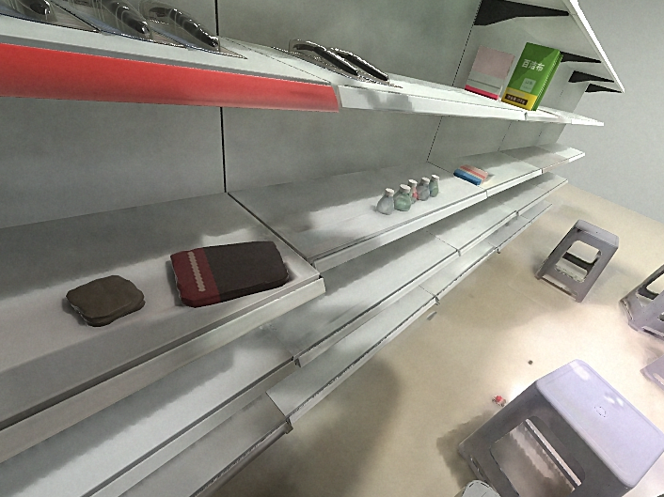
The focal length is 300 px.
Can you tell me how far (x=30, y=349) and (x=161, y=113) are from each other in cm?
40.7

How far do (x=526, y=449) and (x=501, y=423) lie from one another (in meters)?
0.37

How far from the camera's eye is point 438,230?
1410 mm

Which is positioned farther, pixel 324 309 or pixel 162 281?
pixel 324 309

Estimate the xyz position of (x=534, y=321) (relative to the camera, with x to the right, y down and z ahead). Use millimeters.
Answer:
(1270, 450, 1605)

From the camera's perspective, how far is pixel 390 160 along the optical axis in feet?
3.64

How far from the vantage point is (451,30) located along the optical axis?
95.2cm

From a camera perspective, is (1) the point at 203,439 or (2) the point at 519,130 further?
(2) the point at 519,130

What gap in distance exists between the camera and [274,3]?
613 millimetres

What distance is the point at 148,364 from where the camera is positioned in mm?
392

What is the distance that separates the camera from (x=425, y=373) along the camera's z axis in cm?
125.7

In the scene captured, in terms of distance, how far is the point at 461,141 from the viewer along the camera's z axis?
1.40 m

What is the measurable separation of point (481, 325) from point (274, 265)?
1.44 m

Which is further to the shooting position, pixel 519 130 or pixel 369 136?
pixel 519 130

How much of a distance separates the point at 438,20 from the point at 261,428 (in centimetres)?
132.7

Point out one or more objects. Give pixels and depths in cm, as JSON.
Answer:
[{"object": "small dark packet", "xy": [100, 295], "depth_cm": 43.9}]

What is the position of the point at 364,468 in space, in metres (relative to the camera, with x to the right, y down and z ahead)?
(0.132, 0.719, 0.952)

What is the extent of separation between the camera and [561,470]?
942mm
